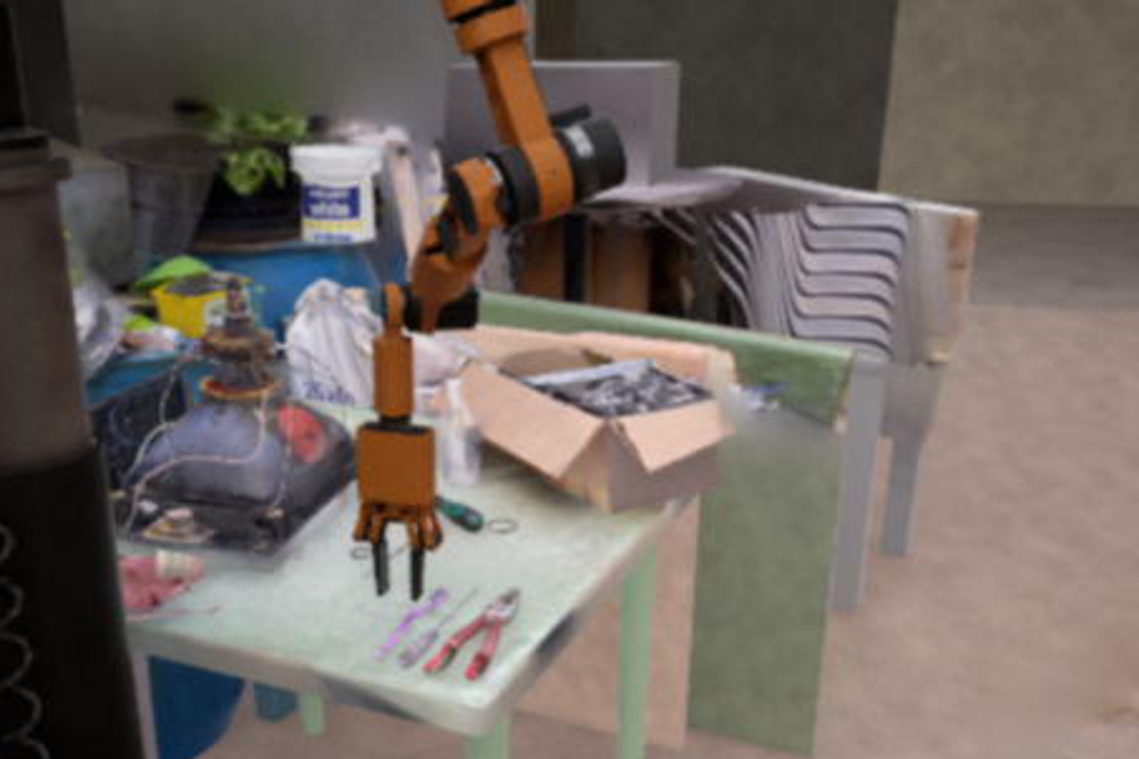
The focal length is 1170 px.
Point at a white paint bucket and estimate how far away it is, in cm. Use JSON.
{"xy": [350, 227], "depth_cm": 247.7}
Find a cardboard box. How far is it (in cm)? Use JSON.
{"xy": [682, 446], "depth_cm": 164.5}
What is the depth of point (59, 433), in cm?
106.0
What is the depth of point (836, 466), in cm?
211.2
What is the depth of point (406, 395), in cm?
125.4
